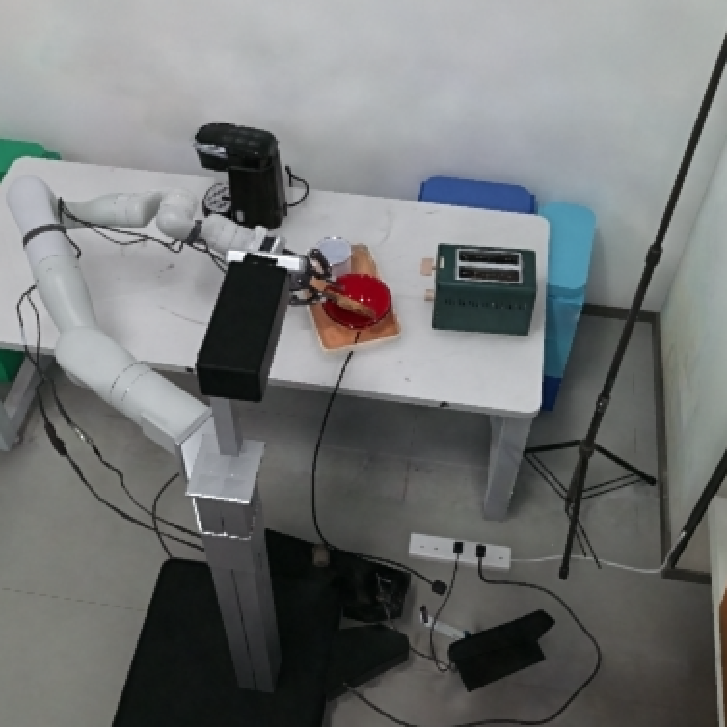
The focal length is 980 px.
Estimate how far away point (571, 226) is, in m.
2.480
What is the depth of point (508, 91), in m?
2.388
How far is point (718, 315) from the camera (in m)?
2.246
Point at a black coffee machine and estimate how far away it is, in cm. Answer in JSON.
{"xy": [263, 164], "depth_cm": 226.9}
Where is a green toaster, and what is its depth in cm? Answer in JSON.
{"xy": [475, 299], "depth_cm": 212.4}
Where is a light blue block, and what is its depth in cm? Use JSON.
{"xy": [562, 282], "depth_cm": 235.6}
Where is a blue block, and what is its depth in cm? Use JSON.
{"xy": [517, 201], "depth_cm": 253.8}
